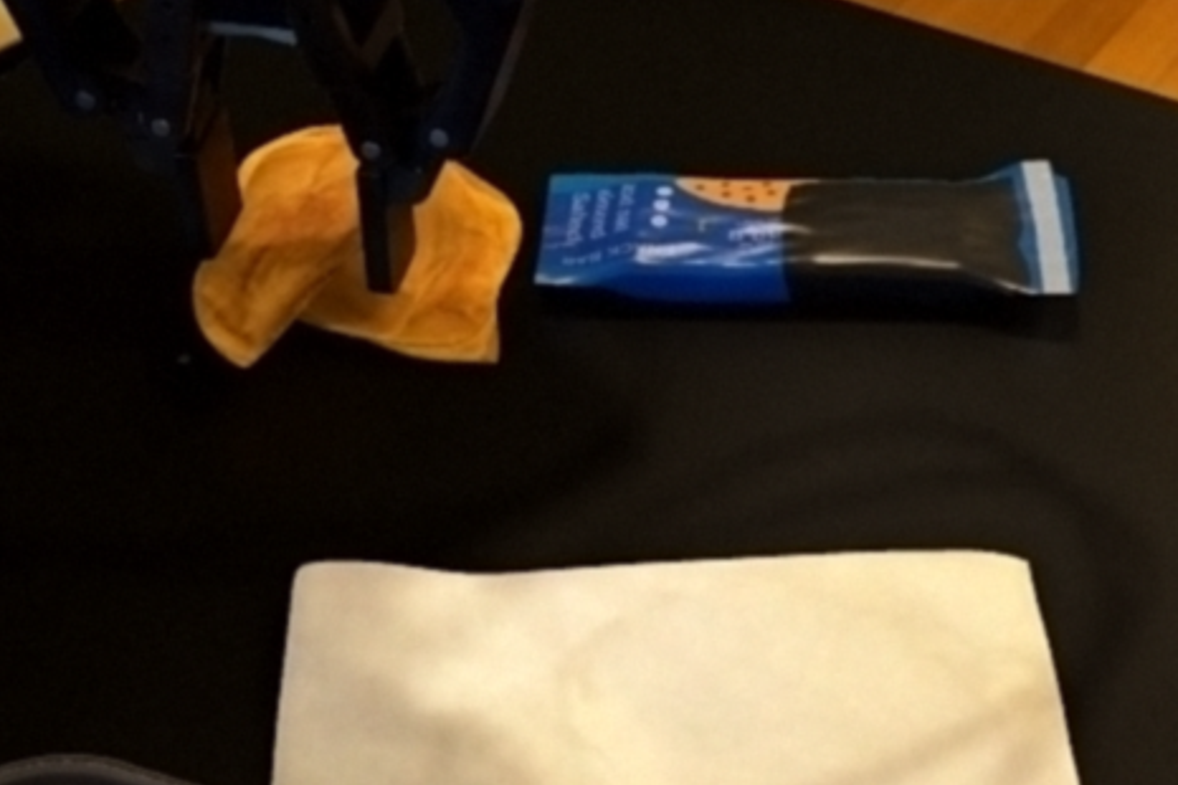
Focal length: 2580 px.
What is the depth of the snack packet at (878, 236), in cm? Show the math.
Physical size: about 13.8 cm
Endpoints: (539, 246), (1073, 231)
Apparent size = sqrt((1073 - 539)^2 + (246 - 231)^2) = 534 px
Distance = focal length * physical size / apparent size = 2580 * 13.8 / 534 = 66.7 cm
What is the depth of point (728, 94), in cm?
74.2
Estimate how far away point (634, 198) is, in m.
0.68
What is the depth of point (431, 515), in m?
0.60
